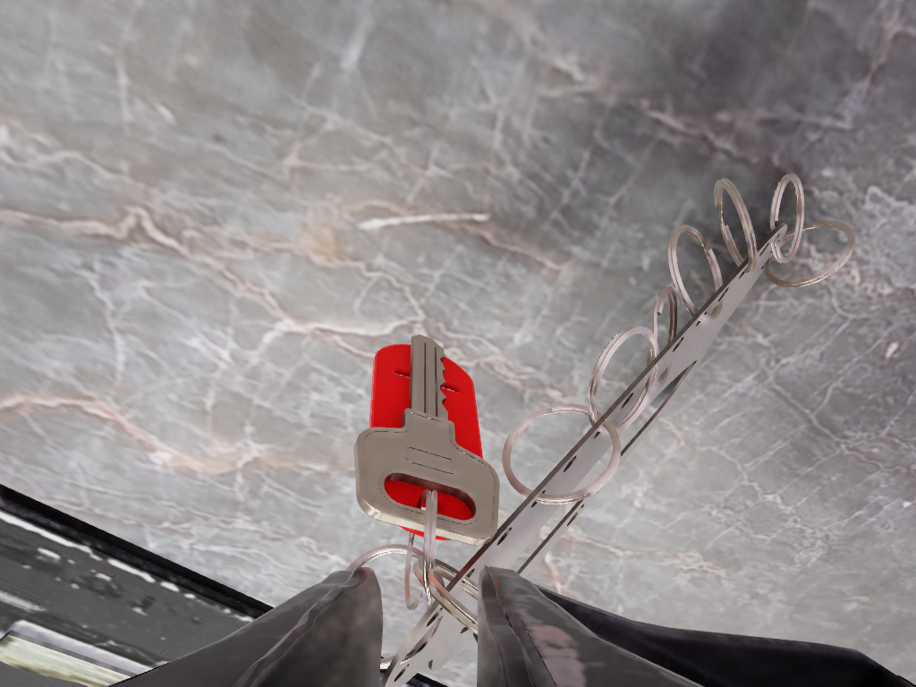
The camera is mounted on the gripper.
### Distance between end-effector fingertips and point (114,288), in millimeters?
about 144 millimeters

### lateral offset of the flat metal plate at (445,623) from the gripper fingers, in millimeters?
2 millimeters right

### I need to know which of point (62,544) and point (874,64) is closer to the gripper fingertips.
point (874,64)

